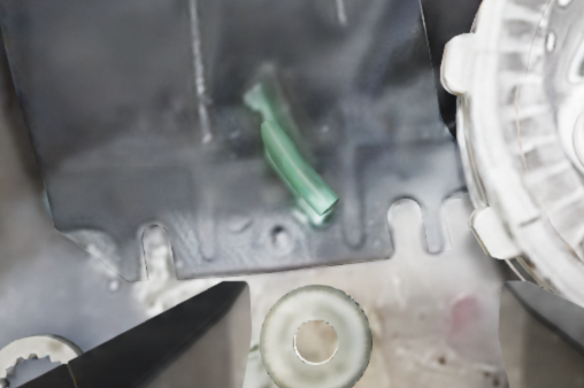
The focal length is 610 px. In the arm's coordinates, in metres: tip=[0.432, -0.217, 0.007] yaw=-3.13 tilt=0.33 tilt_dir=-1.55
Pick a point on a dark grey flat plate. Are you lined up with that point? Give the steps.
Dark grey flat plate: at (306, 25)
Where the gripper would land: (370, 273)
Gap right in the image ≈ -0.016 m
Gap up in the image ≈ 0.064 m
Image right, in the arm's axes = (cos(yaw), sin(yaw)) = (cos(-3.13), sin(-3.13)) = (-1.000, -0.012)
Image up, in the arm's axes = (-sin(yaw), cos(yaw)) = (0.012, -1.000)
Move = gap right × image right + gap up × image up = -0.016 × (-1.000, -0.012) + 0.064 × (0.012, -1.000) = (0.017, -0.064) m
Goal = tip + move = (0.432, -0.217) + (0.017, -0.064) = (0.449, -0.281) m
Length of the move = √(0.017² + (-0.064)²) = 0.066 m
Lined up (within 0.02 m)? 0.066 ≥ 0.02, so no
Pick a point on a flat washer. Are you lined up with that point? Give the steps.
Flat washer: at (290, 372)
Where the gripper would land: (370, 273)
Gap right in the image ≈ -0.020 m
Gap up in the image ≈ -0.025 m
Image right, in the arm's axes = (cos(yaw), sin(yaw)) = (cos(-3.13), sin(-3.13)) = (-1.000, -0.012)
Image up, in the arm's axes = (-sin(yaw), cos(yaw)) = (0.012, -1.000)
Move = gap right × image right + gap up × image up = -0.020 × (-1.000, -0.012) + (-0.025) × (0.012, -1.000) = (0.020, 0.025) m
Goal = tip + move = (0.432, -0.217) + (0.020, 0.025) = (0.452, -0.192) m
Length of the move = √(0.020² + 0.025²) = 0.032 m
Lined up (within 0.02 m)? 0.032 ≥ 0.02, so no
